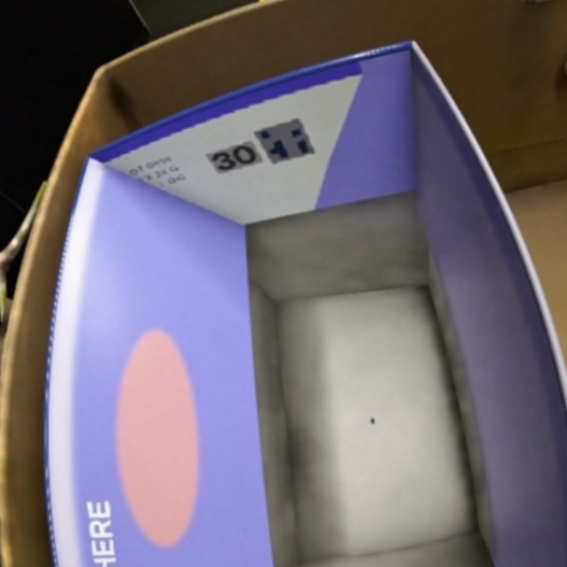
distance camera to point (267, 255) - 0.267 m.
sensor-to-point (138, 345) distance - 0.141 m.
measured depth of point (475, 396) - 0.133 m.
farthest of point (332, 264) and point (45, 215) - Point (332, 264).
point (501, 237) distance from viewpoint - 0.079 m.
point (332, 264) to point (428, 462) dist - 0.191 m.
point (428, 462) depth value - 0.273 m.
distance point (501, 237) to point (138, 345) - 0.134 m.
